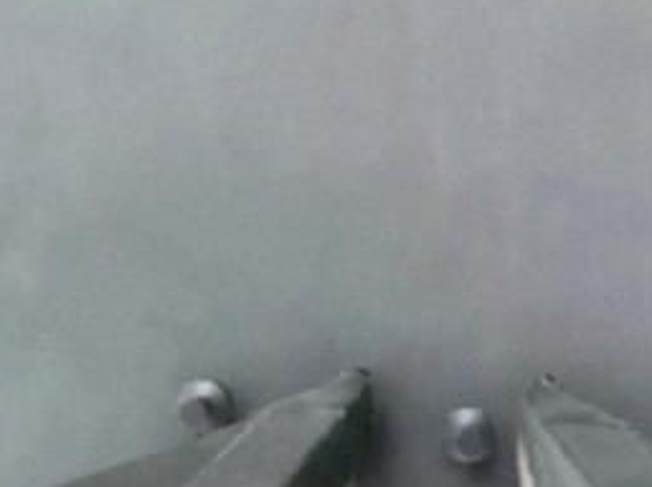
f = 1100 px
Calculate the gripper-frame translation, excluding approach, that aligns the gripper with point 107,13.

5.2 centimeters left, 5.4 centimeters up

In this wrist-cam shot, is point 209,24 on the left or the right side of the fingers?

Left

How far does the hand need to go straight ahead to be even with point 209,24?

2.7 centimeters

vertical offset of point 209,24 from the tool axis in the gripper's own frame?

5.3 centimeters up

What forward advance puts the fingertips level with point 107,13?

2.8 centimeters

